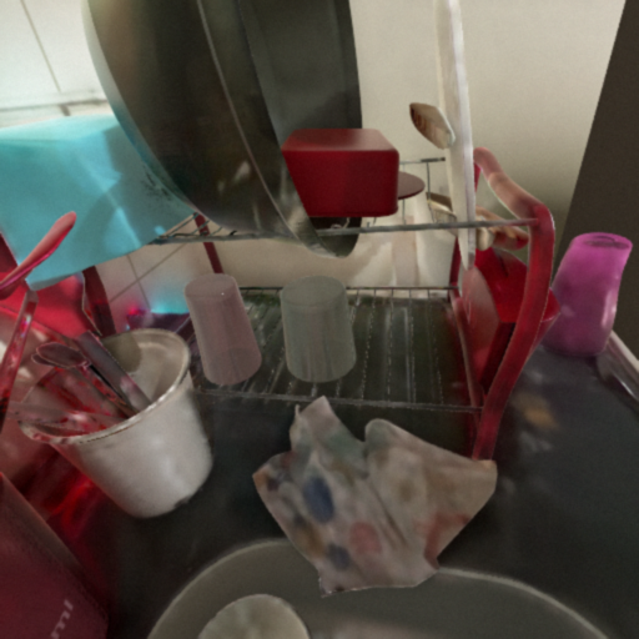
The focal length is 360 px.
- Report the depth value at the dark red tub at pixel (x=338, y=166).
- 243 mm.
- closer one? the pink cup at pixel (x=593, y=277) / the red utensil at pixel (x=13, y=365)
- The red utensil.
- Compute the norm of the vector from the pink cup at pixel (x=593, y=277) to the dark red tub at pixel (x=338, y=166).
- 304 mm.
